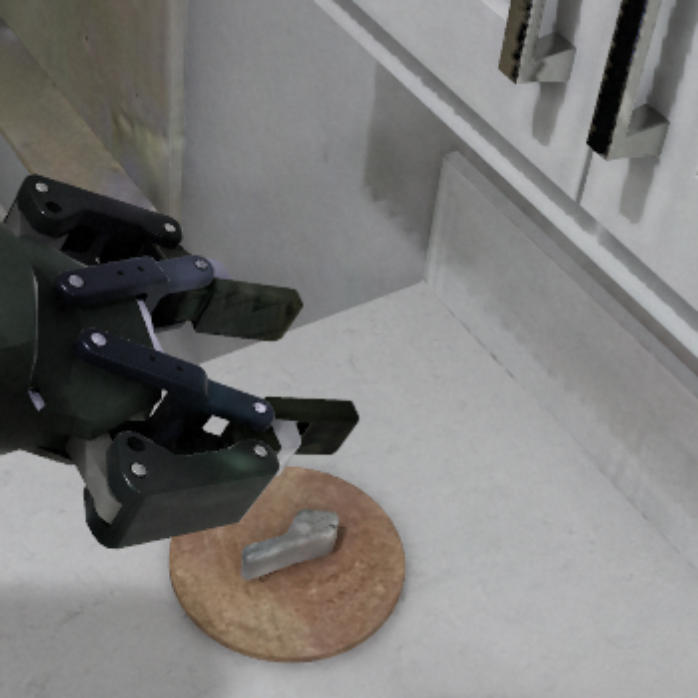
[request] What distance separates the surface at (140, 419) from the camera? In centimetres, please. Reply in plain English.
[reply] Roughly 47 centimetres from the viewpoint.
[request] What distance separates the grey block located at (316, 541) from the camera? In centimetres, please. Reply in plain English.
[reply] Roughly 114 centimetres from the viewpoint.
[request] What distance separates the surface at (415, 355) from the camera? In centimetres, please. Reply in plain English.
[reply] Roughly 135 centimetres from the viewpoint.
[request] What distance separates the surface at (629, 361) from the camera? In centimetres, please. Reply in plain English.
[reply] Roughly 119 centimetres from the viewpoint.
[request] What distance separates the surface at (348, 142) from the camera? In centimetres, please. Reply in plain English.
[reply] Roughly 149 centimetres from the viewpoint.
